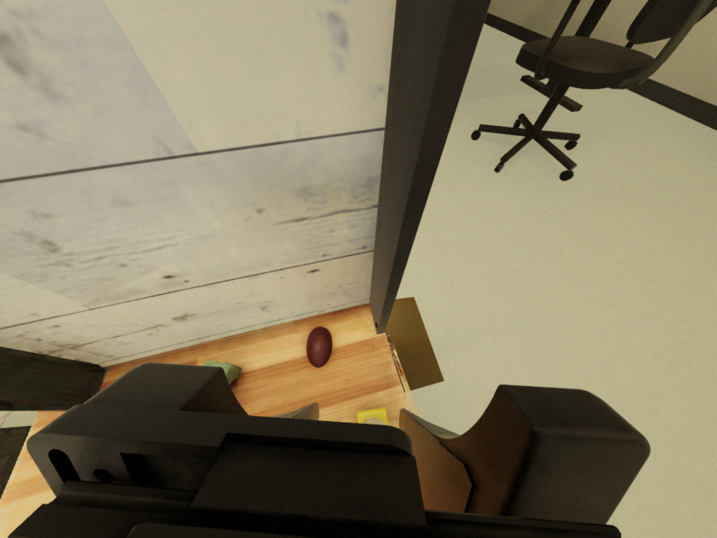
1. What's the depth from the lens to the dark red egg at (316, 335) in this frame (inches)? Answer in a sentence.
It's about 10.7 in away.
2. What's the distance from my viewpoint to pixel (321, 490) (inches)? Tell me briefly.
Depth: 1.2 in.
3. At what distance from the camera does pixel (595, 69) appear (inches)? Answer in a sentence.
The depth is 36.5 in.
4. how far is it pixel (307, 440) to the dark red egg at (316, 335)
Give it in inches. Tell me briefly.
Around 9.8 in, point to point.
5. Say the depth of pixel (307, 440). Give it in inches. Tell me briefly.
Around 1.3 in.
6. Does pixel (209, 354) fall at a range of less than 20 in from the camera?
yes
